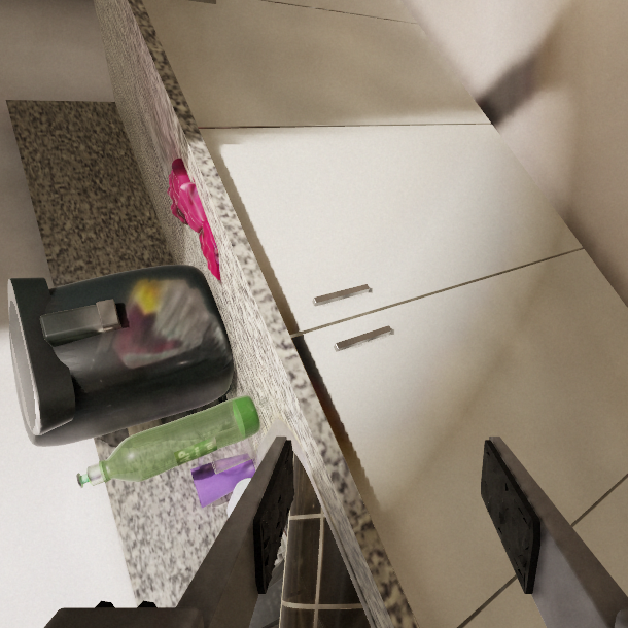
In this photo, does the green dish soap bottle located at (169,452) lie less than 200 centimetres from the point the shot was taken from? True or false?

true

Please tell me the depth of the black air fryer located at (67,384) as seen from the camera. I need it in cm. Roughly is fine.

68

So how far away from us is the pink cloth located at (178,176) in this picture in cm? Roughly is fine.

72

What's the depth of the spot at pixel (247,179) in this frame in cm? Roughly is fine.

69

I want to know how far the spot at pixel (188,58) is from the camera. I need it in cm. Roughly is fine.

81

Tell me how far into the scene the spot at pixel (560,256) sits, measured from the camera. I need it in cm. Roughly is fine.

81

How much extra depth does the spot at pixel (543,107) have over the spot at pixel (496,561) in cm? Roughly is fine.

49

